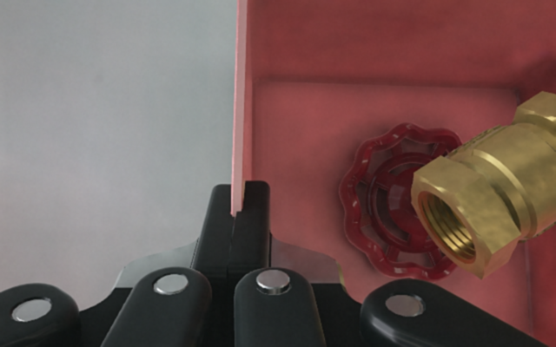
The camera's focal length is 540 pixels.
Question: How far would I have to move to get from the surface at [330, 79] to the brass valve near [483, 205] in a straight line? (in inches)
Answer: 3.4 in

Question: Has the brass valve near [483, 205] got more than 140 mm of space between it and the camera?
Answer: no

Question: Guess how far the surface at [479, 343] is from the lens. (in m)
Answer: 0.067 m

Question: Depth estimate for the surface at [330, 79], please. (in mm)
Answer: 176 mm

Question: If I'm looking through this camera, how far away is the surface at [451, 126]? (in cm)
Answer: 18.0 cm

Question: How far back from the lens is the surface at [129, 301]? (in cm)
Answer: 7.7 cm

